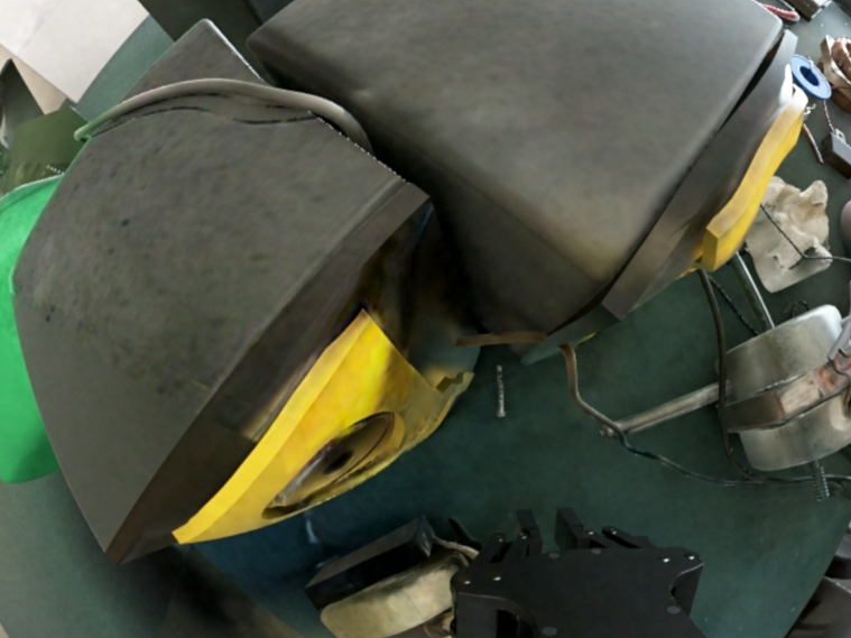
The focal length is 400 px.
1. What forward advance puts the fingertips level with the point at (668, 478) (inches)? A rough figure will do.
1 in forward.
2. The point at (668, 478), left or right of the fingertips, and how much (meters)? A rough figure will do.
0.08 m right.
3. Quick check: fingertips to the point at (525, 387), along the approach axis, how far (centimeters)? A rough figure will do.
4 cm forward.
